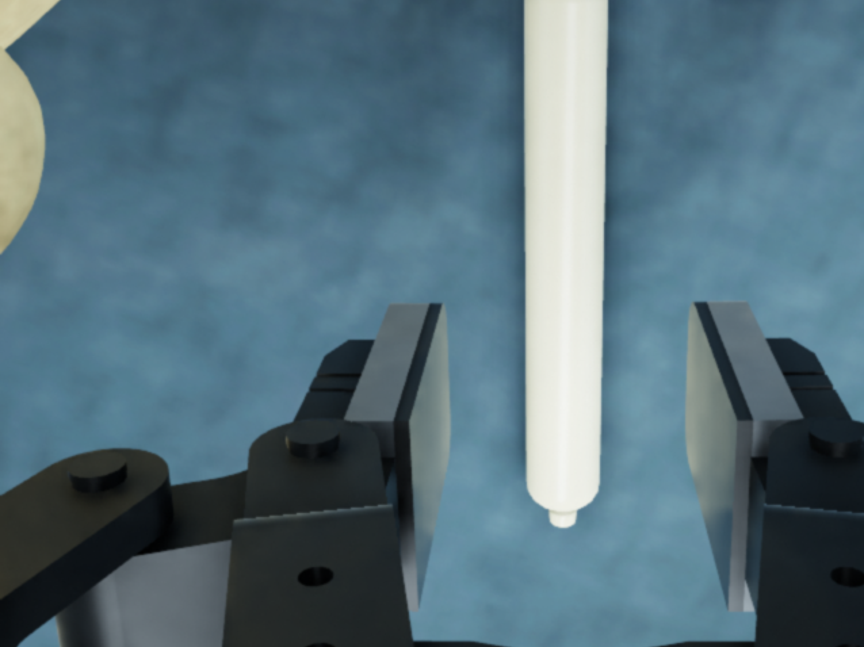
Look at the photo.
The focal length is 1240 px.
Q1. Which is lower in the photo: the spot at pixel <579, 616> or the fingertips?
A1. the spot at pixel <579, 616>

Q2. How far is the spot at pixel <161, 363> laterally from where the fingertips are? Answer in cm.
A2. left: 6.8 cm

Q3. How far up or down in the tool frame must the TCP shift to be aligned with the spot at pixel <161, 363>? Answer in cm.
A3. down: 1.9 cm

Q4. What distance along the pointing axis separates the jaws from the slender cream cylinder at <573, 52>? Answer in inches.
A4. 1.5 in

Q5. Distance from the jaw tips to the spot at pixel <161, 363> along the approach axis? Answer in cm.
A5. 5.2 cm

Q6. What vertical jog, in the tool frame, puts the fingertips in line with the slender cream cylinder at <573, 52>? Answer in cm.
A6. up: 3.6 cm

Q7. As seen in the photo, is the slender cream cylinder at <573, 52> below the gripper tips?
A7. no

